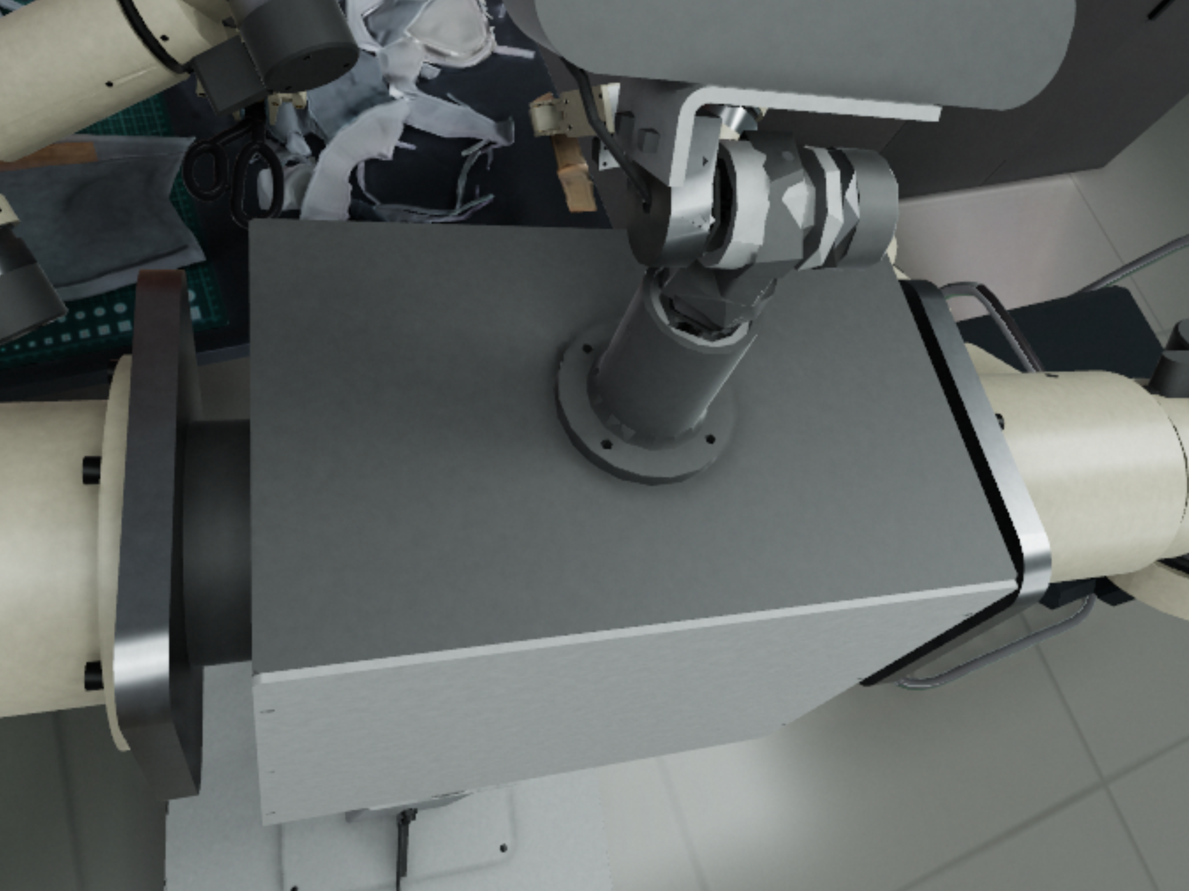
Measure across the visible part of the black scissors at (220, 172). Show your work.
Actual size ≈ 7.9 cm
Endpoints: (183, 183), (278, 157)
Apparent size = √((278 − 183)² + (183 − 157)²) = 98 px
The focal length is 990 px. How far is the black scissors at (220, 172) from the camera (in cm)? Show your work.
Distance = focal length × actual size / apparent size = 990 × 7.9 / 98 = 79.8 cm
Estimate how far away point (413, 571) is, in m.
0.325
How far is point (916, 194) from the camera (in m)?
2.371
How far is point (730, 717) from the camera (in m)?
0.517
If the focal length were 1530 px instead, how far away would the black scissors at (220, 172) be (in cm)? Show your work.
Distance = focal length × actual size / apparent size = 1530 × 7.9 / 98 = 123.3 cm
